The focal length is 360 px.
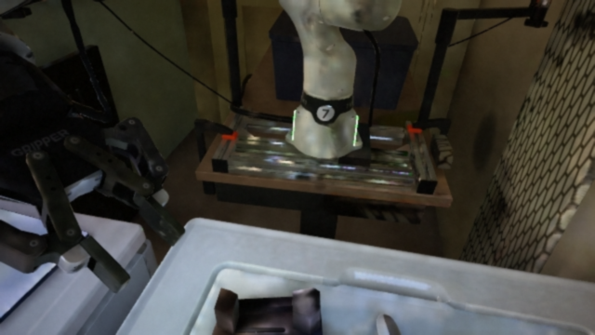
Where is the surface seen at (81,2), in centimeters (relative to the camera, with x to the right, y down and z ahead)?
(-92.0, -70.2, 152.4)

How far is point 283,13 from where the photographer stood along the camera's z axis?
4.077 ft

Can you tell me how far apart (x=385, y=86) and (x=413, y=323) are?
0.792m

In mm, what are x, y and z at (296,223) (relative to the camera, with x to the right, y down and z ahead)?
(-7, 297, 1894)

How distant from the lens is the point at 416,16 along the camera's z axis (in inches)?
67.69

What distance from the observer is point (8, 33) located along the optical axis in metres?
0.250

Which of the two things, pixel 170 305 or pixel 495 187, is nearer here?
pixel 170 305

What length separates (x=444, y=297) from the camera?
50.4 centimetres

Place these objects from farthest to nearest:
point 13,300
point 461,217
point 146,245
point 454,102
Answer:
point 454,102
point 461,217
point 146,245
point 13,300

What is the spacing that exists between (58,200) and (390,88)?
102.1 cm

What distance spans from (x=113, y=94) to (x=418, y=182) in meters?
1.586

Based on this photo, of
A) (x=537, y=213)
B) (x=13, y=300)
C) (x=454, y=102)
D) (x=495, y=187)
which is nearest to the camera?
(x=13, y=300)

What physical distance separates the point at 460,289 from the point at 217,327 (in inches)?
13.36

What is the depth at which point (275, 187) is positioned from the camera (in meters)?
0.861

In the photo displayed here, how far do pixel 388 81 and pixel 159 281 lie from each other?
2.834 ft

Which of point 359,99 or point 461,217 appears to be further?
point 461,217

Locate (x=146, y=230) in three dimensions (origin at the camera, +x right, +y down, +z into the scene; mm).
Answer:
(-773, 321, 1834)

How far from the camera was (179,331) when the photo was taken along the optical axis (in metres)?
0.449

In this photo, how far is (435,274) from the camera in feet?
1.740

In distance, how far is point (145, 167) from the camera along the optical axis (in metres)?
0.299

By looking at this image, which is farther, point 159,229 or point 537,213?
point 537,213

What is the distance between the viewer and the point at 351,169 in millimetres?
827

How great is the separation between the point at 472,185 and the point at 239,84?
3.356 ft
